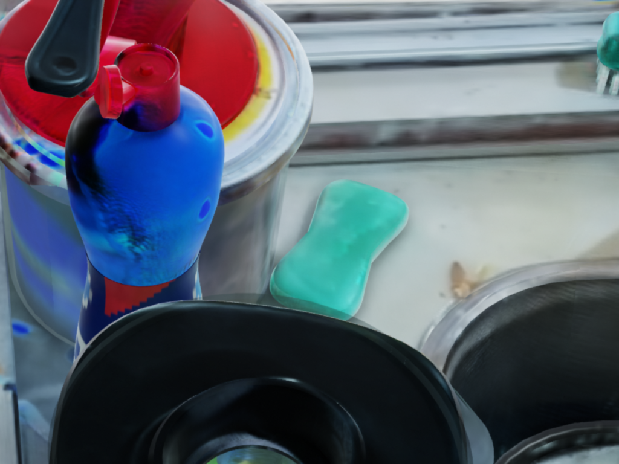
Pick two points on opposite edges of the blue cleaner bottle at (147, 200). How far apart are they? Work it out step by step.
True size: about 6.4 cm
Edge pixels: (70, 204), (218, 198)
Size in pixels = sqrt((218 - 70)^2 + (204 - 198)^2) = 148 px
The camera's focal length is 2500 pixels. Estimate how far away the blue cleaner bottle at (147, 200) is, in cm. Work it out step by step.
Depth = focal length * true size / size in pixels = 2500 * 6.4 / 148 = 108.1 cm
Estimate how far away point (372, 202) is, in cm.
131.9
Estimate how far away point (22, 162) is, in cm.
115.3
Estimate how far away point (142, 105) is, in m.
1.033
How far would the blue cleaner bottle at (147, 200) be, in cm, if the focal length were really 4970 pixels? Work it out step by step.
Depth = focal length * true size / size in pixels = 4970 * 6.4 / 148 = 214.9 cm
